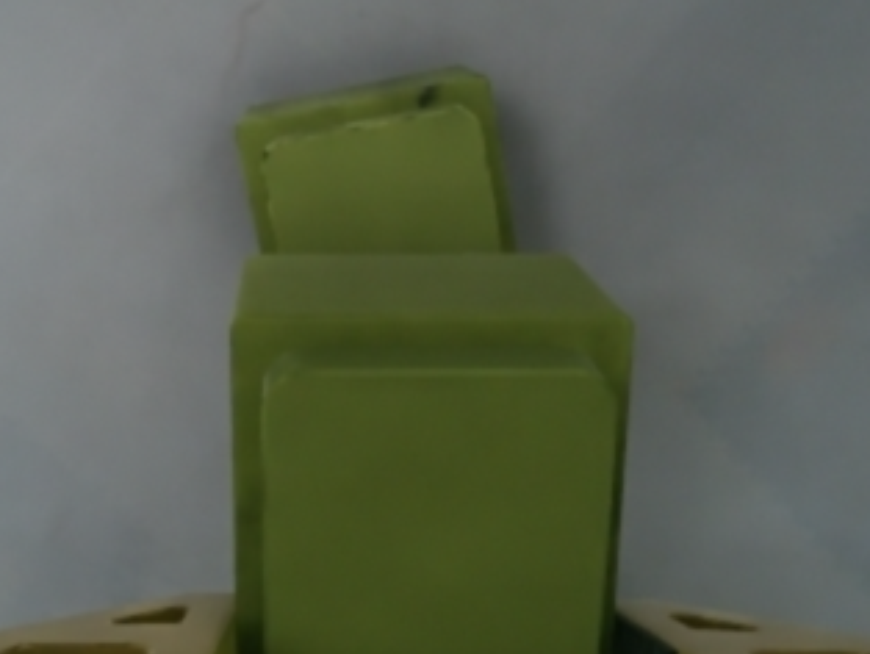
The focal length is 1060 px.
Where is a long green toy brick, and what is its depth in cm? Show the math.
Pixel: (397, 494)
Opposite edges: (233, 484), (622, 484)
Span in pixels = 622 - 233 = 389 px
Physical span ≈ 3.0 cm
Depth = focal length × physical span / span in pixels = 1060 × 3.0 / 389 = 8.2 cm
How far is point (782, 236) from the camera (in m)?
0.152
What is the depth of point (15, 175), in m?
0.151
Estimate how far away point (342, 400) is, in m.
0.079
